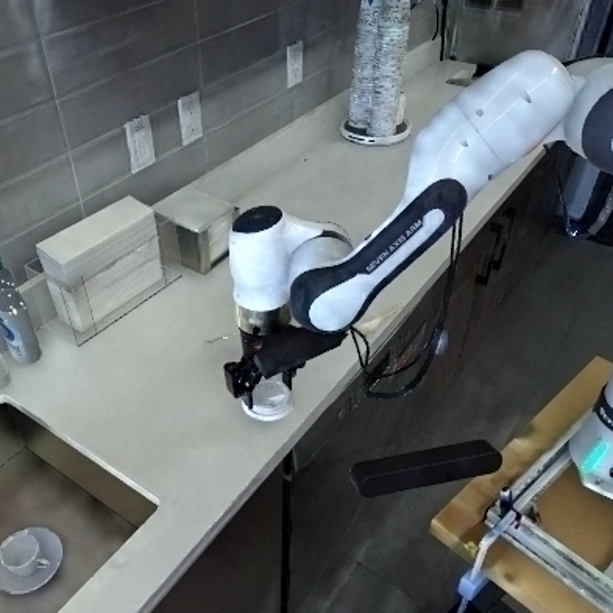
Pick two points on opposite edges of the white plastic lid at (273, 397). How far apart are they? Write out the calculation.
Physical span ≈ 8.1 cm
Edge pixels: (255, 418), (285, 384)
Apparent span = √((285 - 255)² + (418 - 384)²) = 45 px
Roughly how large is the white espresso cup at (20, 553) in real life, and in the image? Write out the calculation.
Physical span ≈ 6.7 cm
Edge pixels: (12, 538), (31, 572)
Apparent span = √((31 - 12)² + (572 - 538)²) = 39 px
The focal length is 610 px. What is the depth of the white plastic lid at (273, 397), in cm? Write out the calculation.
Distance = focal length · physical span / apparent span = 610 · 8.1 / 45 = 109.8 cm
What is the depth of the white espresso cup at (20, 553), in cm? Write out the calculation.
Distance = focal length · physical span / apparent span = 610 · 6.7 / 39 = 104.8 cm
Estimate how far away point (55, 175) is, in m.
1.185
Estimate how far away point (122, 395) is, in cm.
112.8
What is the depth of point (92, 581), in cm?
86.1
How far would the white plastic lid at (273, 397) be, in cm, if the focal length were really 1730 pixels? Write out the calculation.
Distance = focal length · physical span / apparent span = 1730 · 8.1 / 45 = 311.4 cm
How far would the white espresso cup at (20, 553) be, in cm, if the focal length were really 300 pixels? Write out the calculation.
Distance = focal length · physical span / apparent span = 300 · 6.7 / 39 = 51.5 cm
